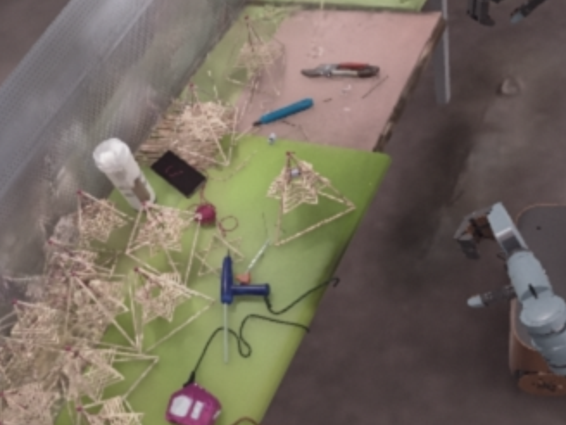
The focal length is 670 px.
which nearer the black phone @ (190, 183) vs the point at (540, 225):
the black phone @ (190, 183)
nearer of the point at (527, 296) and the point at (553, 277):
the point at (527, 296)
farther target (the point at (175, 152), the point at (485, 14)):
the point at (175, 152)
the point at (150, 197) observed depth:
1.64 metres
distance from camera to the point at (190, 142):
1.75 metres
